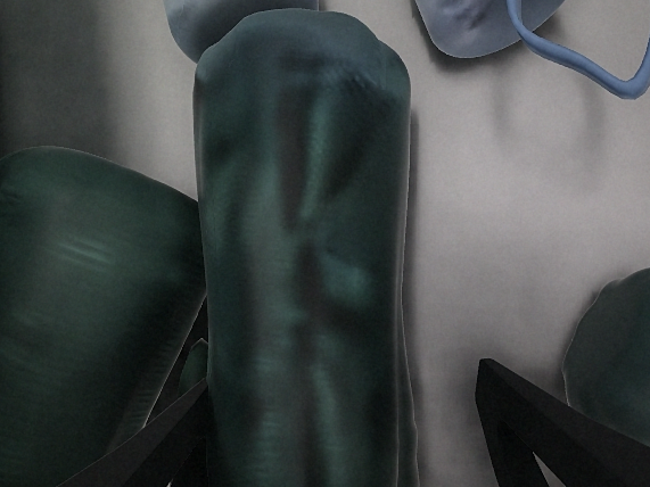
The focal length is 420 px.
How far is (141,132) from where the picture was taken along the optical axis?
15.6 centimetres

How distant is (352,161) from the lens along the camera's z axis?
99 mm

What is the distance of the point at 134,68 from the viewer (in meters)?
0.161

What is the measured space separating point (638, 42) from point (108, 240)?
0.180m

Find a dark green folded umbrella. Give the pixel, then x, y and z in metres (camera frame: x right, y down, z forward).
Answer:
(263, 91), at (-0.014, -0.035, 0.098)

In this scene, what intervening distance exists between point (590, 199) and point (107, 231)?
14.3 cm

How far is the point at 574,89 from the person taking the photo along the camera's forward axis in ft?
0.474

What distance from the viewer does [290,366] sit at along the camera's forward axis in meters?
0.090

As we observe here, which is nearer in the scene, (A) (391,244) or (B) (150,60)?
(A) (391,244)

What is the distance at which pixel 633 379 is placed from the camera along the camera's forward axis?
9.1 cm

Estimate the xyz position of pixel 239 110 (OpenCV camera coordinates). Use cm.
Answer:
(-2.0, -3.1, 10.0)

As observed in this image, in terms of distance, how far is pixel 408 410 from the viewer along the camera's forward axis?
0.335ft

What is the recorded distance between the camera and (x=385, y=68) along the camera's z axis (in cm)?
11.0

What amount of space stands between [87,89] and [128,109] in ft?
0.062

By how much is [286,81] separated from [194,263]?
0.052m

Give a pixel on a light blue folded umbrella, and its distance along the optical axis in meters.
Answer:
[485, 6], 0.118 meters

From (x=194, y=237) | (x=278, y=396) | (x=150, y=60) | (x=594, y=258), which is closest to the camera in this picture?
(x=278, y=396)

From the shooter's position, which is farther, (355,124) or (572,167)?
(572,167)

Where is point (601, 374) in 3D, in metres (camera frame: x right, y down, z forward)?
(0.066, 0.031, 0.098)
